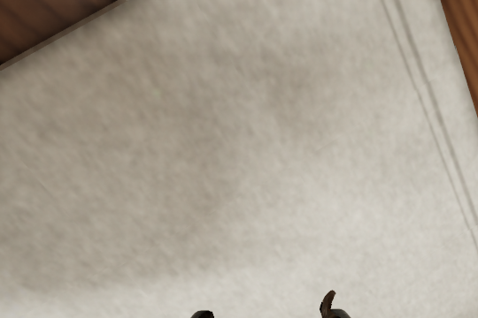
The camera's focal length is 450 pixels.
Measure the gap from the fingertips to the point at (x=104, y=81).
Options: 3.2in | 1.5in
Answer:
3.2in
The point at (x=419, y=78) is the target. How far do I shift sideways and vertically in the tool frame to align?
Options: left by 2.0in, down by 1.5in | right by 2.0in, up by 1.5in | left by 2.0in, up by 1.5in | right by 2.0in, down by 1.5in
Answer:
right by 2.0in, up by 1.5in
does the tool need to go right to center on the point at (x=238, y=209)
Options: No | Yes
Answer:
No
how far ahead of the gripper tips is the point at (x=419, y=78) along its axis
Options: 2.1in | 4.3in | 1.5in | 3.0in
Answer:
3.0in
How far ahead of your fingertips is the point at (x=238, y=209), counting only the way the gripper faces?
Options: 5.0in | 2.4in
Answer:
2.4in
